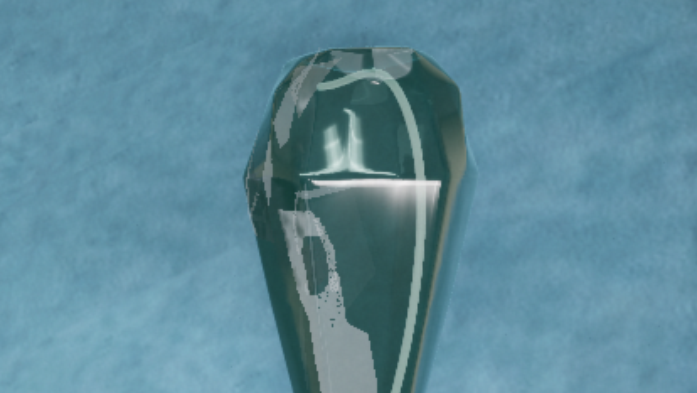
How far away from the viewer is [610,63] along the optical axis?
1.290ft

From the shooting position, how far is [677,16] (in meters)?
0.401

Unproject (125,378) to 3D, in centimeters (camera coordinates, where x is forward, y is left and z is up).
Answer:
(33.9, 11.9, -9.7)

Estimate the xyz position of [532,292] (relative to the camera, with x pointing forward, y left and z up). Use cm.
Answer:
(37.1, -9.6, -5.2)

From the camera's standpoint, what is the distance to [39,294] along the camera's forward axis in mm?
340

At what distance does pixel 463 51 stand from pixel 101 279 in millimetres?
233

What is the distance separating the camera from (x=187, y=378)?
1.125 ft

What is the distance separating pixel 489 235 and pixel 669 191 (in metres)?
0.099

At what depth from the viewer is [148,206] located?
0.353m

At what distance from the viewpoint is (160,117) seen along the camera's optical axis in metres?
0.361

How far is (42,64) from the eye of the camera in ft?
1.171

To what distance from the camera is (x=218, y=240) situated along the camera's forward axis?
355 mm
